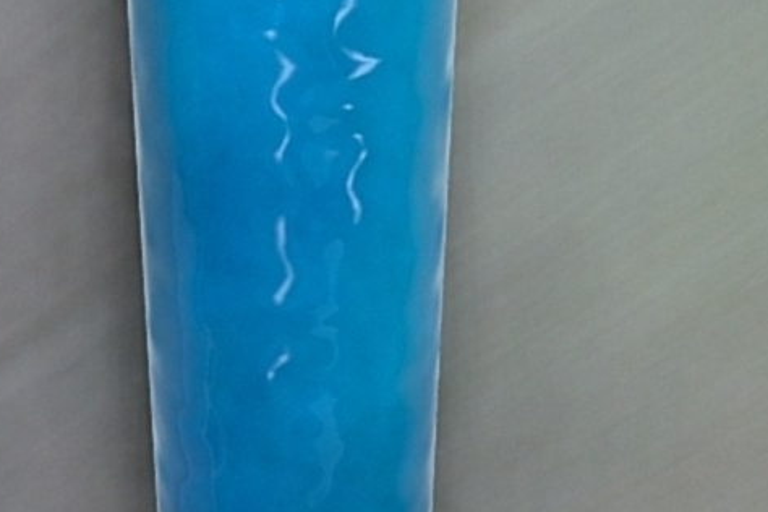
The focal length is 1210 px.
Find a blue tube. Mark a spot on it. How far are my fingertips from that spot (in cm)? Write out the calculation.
Where the fingertips would meet: at (366, 336), depth ≈ 7.1 cm
Blue tube: at (329, 366), depth ≈ 16.5 cm
Forward = object depth − fingertip depth = 16.5 − 7.1 = 9.4 cm
Right of the fingertips ≈ 0.3 cm
Down from the fingertips ≈ 1.4 cm
Distance = √(forward² + right² + down²) = √(9.4² + 0.3² + 1.4²) = 9.5 cm
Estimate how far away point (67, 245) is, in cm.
20.7
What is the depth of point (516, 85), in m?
0.196
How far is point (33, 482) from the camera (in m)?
0.226
